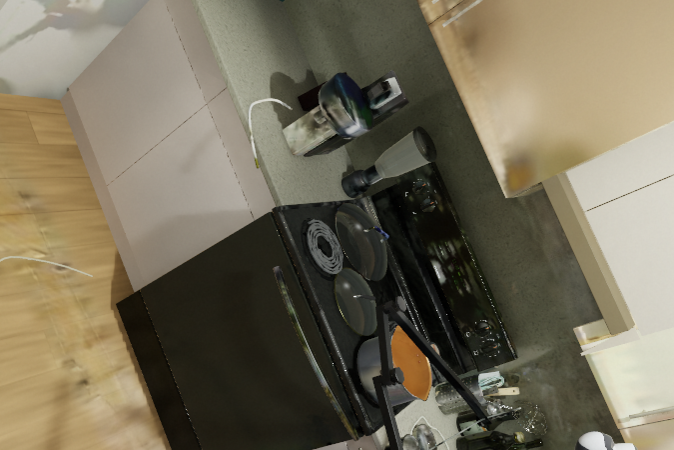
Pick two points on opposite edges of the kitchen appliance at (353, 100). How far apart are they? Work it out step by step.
True size: about 43.4 cm
Edges: (286, 139), (398, 76)
Apparent size = sqrt((398 - 286)^2 + (139 - 76)^2) = 129 px
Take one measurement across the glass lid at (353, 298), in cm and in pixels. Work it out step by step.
True size: about 24.3 cm
Edges: (340, 271), (372, 334)
Apparent size = sqrt((372 - 340)^2 + (334 - 271)^2) = 71 px
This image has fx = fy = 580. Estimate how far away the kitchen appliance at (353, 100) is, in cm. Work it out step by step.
Distance = focal length * true size / apparent size = 580 * 43.4 / 129 = 195.1 cm
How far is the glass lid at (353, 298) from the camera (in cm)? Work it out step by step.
Distance = focal length * true size / apparent size = 580 * 24.3 / 71 = 198.5 cm
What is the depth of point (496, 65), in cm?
175.3
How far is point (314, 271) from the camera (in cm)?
185.2
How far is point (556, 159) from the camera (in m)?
1.701
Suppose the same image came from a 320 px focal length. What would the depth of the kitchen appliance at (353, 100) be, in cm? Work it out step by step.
Distance = focal length * true size / apparent size = 320 * 43.4 / 129 = 107.7 cm
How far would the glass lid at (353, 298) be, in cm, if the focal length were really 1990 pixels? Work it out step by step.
Distance = focal length * true size / apparent size = 1990 * 24.3 / 71 = 681.1 cm
